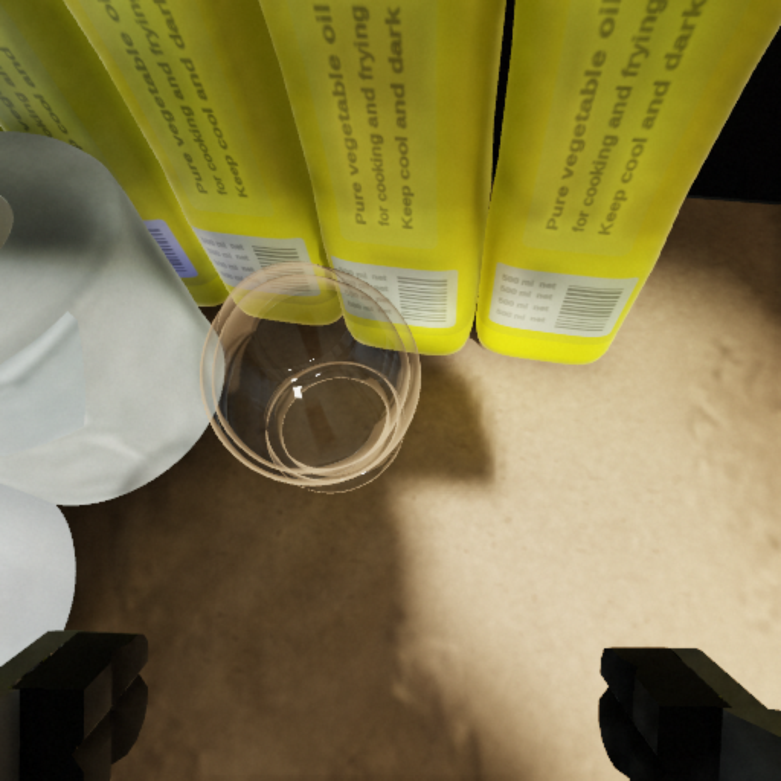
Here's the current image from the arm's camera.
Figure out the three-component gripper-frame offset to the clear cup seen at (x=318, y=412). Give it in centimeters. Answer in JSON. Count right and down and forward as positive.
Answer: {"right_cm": -1.7, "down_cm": -4.0, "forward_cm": 5.6}
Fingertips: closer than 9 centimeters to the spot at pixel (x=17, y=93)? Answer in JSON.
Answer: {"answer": false}
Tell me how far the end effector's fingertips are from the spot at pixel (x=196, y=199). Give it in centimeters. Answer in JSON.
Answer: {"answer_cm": 16.5}
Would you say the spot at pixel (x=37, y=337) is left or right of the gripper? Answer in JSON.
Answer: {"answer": "left"}
